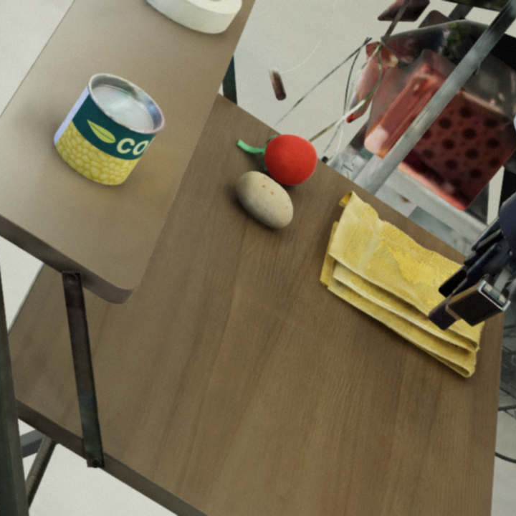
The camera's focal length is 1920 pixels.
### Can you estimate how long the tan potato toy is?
Looks like 0.06 metres.

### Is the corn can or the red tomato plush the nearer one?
Pretty sure it's the corn can.

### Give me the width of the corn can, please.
The corn can: about 0.06 metres.

